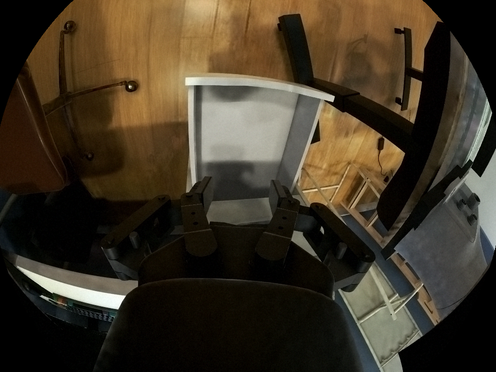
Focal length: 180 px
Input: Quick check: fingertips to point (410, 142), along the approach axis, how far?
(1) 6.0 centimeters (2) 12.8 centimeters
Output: (2) 12.8 centimeters
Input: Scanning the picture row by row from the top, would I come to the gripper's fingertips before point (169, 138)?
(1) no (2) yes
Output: (1) no
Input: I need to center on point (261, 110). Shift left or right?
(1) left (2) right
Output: (2) right
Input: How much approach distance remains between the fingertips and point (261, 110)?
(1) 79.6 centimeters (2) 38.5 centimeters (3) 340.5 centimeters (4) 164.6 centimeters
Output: (2) 38.5 centimeters
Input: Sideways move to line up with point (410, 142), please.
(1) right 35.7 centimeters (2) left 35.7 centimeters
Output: (1) right 35.7 centimeters
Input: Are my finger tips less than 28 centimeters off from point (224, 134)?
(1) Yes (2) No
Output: (2) No
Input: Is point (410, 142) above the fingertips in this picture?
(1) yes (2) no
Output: (1) yes
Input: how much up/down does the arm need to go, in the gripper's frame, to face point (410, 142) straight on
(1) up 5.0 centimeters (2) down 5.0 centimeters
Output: (1) up 5.0 centimeters
